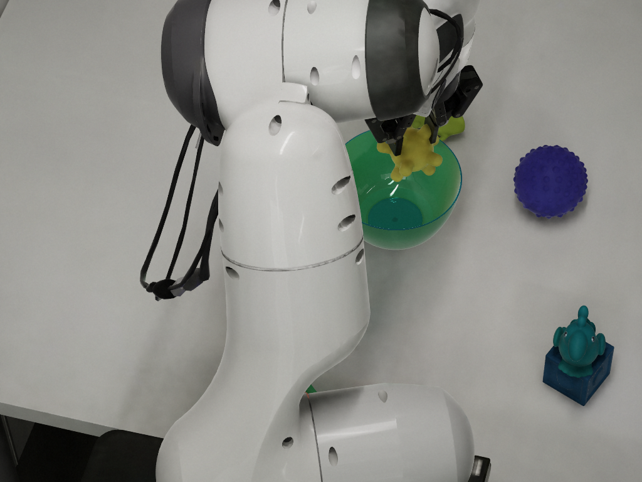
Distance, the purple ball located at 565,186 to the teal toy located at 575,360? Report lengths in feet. 0.9 ft
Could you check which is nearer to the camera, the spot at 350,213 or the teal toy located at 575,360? the spot at 350,213
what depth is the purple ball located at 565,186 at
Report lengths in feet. 7.6 ft
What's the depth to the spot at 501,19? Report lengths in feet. 8.4 ft
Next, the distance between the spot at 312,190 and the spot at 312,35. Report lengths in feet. 0.4 ft
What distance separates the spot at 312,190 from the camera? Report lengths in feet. 4.9 ft
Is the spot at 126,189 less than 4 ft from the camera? no
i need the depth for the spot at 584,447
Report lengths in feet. 7.2 ft
